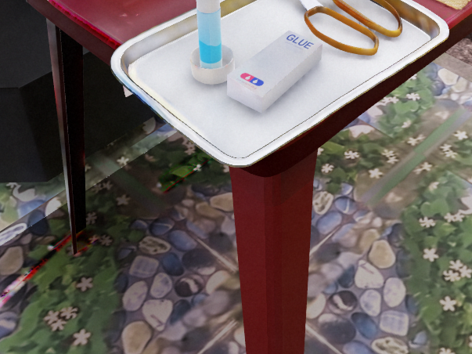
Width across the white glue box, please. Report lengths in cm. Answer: 4.7
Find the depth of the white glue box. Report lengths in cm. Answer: 70.3
